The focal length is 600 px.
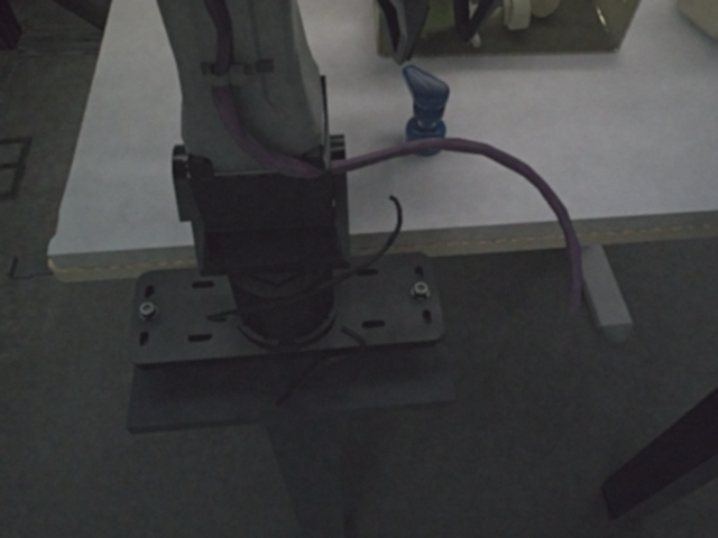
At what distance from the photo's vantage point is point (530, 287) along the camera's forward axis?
1.166 m

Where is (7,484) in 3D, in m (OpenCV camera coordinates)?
(-0.554, 0.340, 0.952)

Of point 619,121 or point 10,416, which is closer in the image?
point 619,121

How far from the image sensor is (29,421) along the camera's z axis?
1010 millimetres

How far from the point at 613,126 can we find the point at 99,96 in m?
0.492

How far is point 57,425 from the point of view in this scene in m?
1.007

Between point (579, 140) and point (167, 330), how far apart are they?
398mm

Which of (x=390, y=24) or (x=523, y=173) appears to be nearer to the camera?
(x=523, y=173)

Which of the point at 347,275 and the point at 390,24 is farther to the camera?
the point at 390,24

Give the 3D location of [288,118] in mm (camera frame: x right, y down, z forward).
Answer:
(-29, -63, 252)

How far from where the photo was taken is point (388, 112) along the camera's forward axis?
57.5 centimetres

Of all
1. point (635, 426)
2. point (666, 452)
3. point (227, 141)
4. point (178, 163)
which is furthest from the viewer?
point (635, 426)

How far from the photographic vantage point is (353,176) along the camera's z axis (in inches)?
20.79

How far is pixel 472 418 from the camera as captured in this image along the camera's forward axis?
3.334ft

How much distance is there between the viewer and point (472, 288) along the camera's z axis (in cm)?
116.4

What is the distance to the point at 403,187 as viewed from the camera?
521 millimetres

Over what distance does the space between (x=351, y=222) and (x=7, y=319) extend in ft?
2.976

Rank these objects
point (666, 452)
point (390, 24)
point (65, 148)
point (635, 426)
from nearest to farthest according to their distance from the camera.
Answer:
point (390, 24)
point (666, 452)
point (635, 426)
point (65, 148)

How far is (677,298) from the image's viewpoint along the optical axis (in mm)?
1153

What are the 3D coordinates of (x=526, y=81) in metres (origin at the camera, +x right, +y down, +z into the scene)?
(0.167, -0.187, 0.603)

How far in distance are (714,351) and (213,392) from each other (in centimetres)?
101.5

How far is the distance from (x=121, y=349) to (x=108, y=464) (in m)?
0.208

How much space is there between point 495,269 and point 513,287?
5.1 cm
